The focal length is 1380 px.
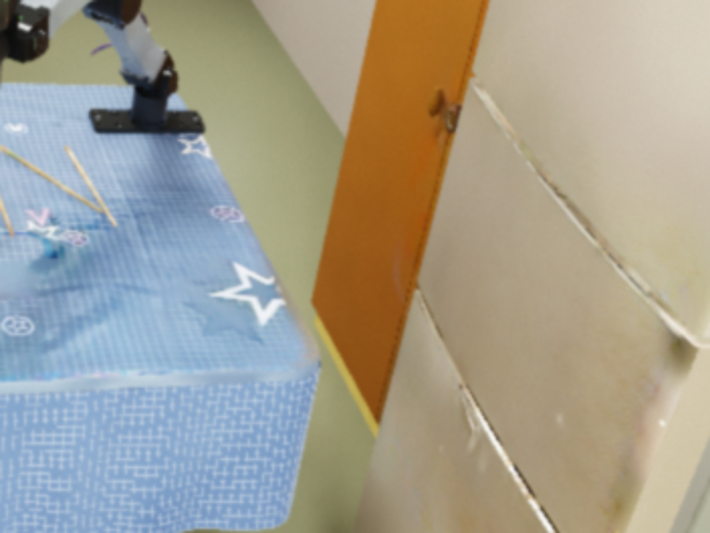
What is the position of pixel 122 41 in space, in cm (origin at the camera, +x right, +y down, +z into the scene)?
(-37.2, -35.9, 217.3)

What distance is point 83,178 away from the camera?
222.2 cm

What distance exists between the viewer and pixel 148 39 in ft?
7.315

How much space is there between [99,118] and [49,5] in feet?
1.632

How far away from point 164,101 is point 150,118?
0.037m

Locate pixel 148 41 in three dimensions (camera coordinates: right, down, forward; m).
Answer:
(-0.339, -0.368, 2.232)

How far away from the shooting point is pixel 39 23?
186.0 cm

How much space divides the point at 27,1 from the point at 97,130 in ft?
1.584

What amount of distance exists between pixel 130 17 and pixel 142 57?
150 mm

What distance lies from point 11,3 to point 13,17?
0.074 feet

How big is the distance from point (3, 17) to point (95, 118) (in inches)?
23.84

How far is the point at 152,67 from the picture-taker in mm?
2275

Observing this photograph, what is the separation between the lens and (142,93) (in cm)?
236.4

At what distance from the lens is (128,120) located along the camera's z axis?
2397 millimetres

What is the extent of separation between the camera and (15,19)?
5.959ft

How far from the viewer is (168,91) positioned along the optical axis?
234.0 centimetres

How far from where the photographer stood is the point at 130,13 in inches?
82.07

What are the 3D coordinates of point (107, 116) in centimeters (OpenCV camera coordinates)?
(-43.4, -26.3, 239.5)
